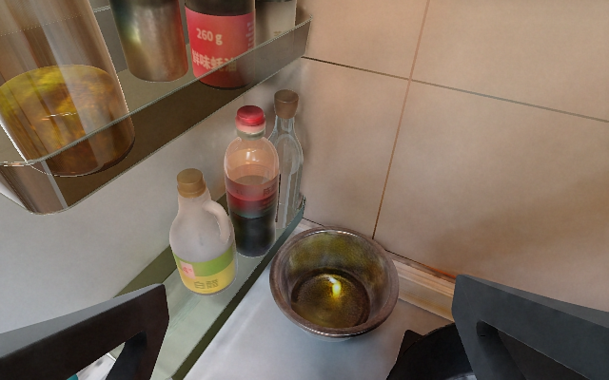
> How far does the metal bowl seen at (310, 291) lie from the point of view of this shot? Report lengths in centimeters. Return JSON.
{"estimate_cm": 59.6}
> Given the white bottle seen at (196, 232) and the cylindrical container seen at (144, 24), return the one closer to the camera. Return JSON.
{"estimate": "cylindrical container"}
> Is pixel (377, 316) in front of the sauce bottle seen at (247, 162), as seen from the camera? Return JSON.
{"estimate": false}
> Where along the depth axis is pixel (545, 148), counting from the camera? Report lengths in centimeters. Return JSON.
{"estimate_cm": 37.8}
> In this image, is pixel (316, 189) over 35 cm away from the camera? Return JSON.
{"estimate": true}
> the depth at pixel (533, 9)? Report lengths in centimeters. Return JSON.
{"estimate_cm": 31.3}
